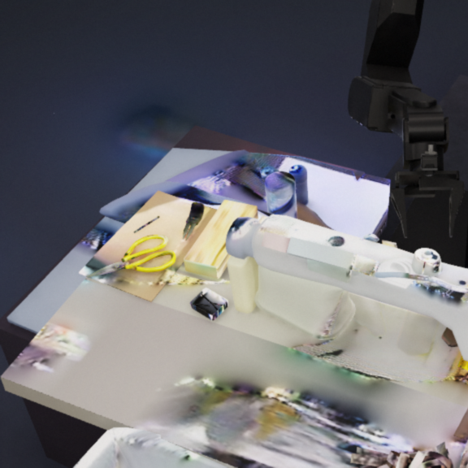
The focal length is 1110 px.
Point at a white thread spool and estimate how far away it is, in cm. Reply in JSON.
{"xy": [425, 256], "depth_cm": 177.7}
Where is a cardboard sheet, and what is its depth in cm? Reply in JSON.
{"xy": [169, 204], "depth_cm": 226.0}
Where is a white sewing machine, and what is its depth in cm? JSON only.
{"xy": [282, 284], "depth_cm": 193.1}
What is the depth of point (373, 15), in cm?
209.3
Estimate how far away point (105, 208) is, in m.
2.527
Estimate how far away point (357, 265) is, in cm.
176.4
